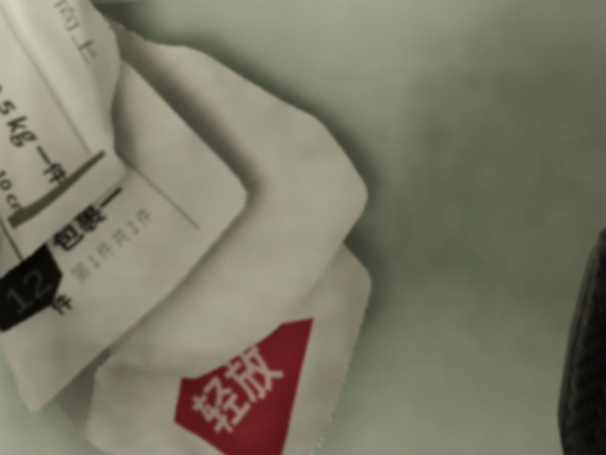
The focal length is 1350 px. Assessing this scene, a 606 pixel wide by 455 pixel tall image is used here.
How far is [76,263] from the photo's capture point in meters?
0.15

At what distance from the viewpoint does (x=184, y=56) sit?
0.528ft

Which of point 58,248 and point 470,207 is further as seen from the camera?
point 470,207

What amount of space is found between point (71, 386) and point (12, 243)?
3.2 centimetres

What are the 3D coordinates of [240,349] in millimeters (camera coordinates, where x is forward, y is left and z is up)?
(165, 8, -15)

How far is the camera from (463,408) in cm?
18.8

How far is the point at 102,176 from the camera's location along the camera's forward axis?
148 millimetres

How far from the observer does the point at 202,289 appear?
6.40 inches

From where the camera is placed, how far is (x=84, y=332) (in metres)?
0.16

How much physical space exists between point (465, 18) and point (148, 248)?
51 mm

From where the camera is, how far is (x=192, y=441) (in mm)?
162

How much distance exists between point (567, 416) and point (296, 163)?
0.171 ft

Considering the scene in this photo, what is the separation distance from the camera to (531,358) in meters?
0.19

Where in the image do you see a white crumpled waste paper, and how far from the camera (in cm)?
[209,260], 16.2 cm

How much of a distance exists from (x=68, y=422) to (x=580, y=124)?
78mm

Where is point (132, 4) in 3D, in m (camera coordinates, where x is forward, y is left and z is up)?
(0.168, 0.021, 0.028)
